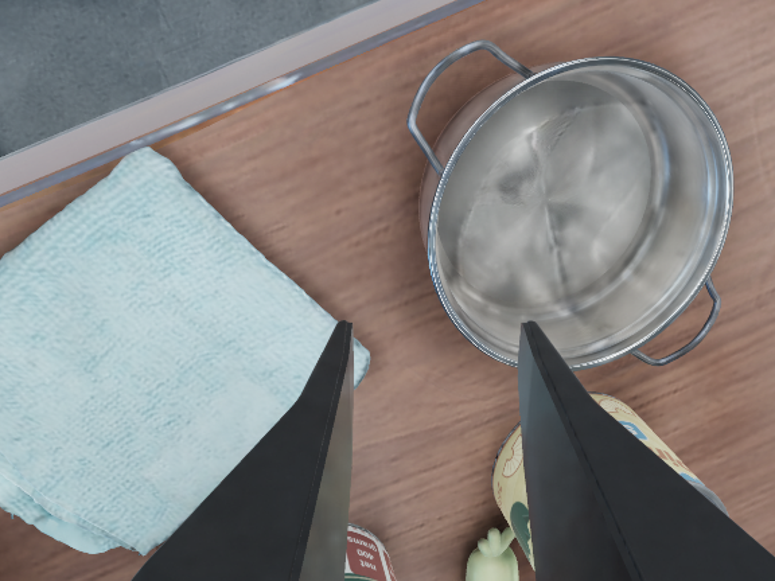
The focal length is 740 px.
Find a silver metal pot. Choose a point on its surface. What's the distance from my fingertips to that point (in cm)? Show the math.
Where the fingertips would meet: pixel (436, 346), depth ≈ 14.8 cm
Silver metal pot: pixel (637, 152), depth ≈ 25.0 cm
Forward = object depth - fingertip depth = 25.0 - 14.8 = 10.2 cm
Right of the fingertips ≈ 7.4 cm
Down from the fingertips ≈ -5.8 cm
Straight-line distance = √(forward² + right² + down²) = √(10.2² + 7.4² + (-5.8)²) = 13.9 cm
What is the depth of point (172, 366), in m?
0.23
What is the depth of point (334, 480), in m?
0.12
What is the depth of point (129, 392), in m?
0.23
